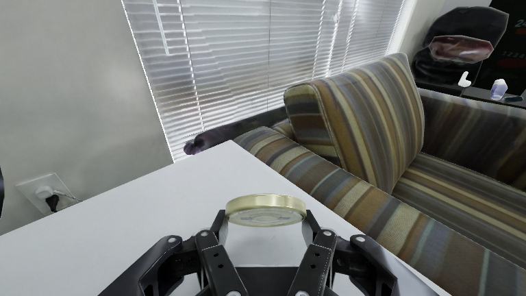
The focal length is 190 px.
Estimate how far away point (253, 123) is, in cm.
86.1
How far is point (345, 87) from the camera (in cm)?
44.5
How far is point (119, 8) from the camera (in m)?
0.47
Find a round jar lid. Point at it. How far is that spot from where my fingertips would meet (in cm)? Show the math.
Where the fingertips would meet: pixel (265, 216), depth ≈ 17.4 cm
Round jar lid: pixel (247, 212), depth ≈ 14.3 cm
Ahead = object depth − fingertip depth = 14.3 − 17.4 = -3.1 cm
Right of the fingertips ≈ -1.4 cm
Down from the fingertips ≈ -1.3 cm
Distance = √(ahead² + right² + down²) = √((-3.1)² + (-1.4)² + (-1.3)²) = 3.6 cm
